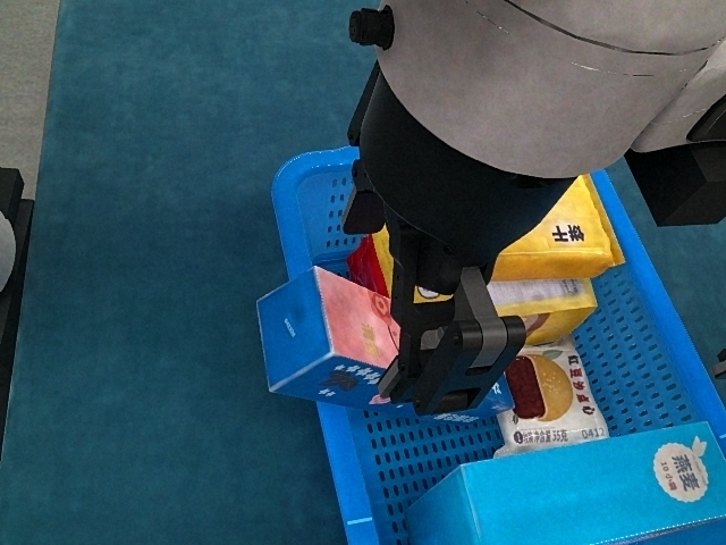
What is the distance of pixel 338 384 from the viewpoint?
0.370m

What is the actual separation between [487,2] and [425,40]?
0.023m

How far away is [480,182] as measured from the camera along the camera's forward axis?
0.199m

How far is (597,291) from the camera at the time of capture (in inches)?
20.91

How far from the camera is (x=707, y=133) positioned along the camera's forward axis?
0.202 metres

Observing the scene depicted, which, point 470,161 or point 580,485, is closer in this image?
point 470,161

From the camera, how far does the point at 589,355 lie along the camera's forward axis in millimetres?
541

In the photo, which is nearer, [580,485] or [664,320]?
[580,485]

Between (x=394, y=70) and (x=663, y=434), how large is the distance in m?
0.308

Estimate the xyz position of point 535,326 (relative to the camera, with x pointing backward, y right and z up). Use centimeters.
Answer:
(-53.4, 13.7, -4.3)

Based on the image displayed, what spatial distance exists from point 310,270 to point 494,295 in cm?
19.1

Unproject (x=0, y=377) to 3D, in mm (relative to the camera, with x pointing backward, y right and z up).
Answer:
(-521, -281, -81)

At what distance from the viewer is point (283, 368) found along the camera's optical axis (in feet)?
1.155

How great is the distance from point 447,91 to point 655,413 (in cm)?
39.4

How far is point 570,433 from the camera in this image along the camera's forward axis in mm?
497

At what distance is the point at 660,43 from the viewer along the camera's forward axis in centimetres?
14.6

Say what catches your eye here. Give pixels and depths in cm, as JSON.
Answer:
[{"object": "blue basket", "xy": [663, 315], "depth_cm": 48.0}]

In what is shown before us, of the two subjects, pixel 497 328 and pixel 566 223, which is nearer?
pixel 497 328
